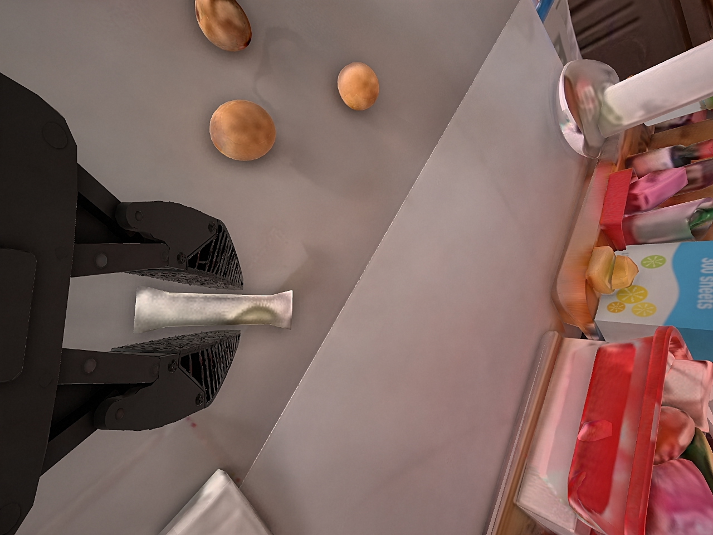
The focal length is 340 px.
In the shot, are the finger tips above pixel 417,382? Yes.
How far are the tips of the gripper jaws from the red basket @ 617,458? Straight-line range from the fingertips to the red basket @ 617,458: 33.0 cm.
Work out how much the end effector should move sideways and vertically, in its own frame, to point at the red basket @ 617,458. The in-plane displacement from the gripper axis to the red basket @ 617,458 amounts to 27.3 cm to the right and 12.3 cm down.
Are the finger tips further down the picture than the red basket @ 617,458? No.
